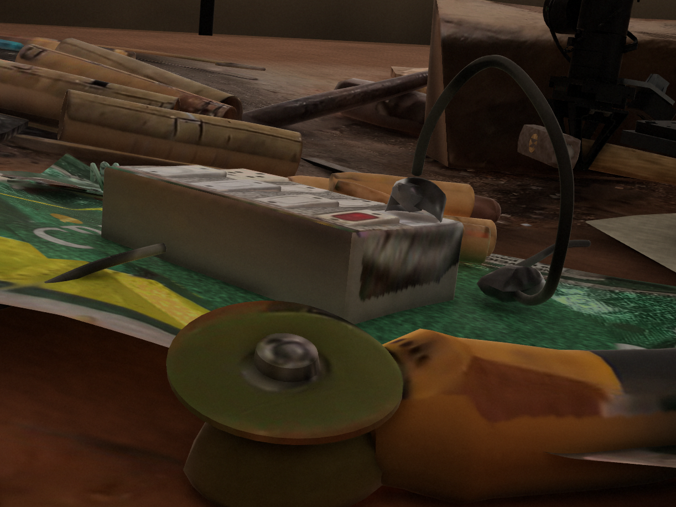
- dist the angle grinder at <315, 395> to the grey mat at <635, 231>?
- 74.7 centimeters
- What's the z-distance of the hollow tube at <113, 133> from the camera?
- 111.2 centimeters
- How far away from the viewer does the grey mat at <635, 231> sit?
- 110.8 centimeters
- Tell me the distance from the camera to the rectangular box at <370, 275>.
- 62.4 centimeters
- How far away does the angle grinder at <315, 395> sit from the point where this was shot?
- 43.3 centimeters
- What's the depth of the surface at <198, 447> in this frame?
- 44.7 centimeters
- Depth to the surface at <26, 213>, please.
- 71.8 centimeters
